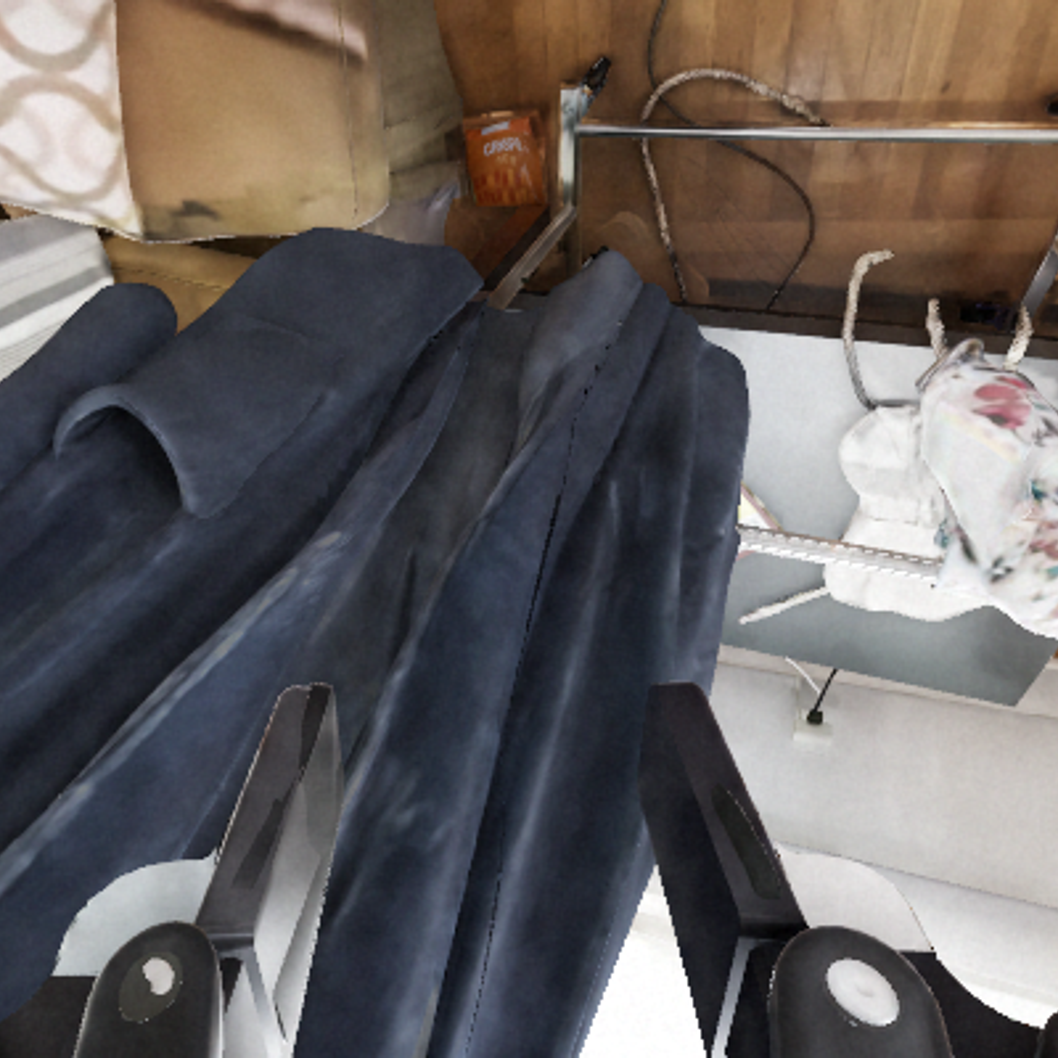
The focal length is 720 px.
From the lens, the cord near (853, 371) is about thirty-three inches away.
The crisps is roughly five inches across.
The estimated depth of the crisps from the camera is forty-nine inches.
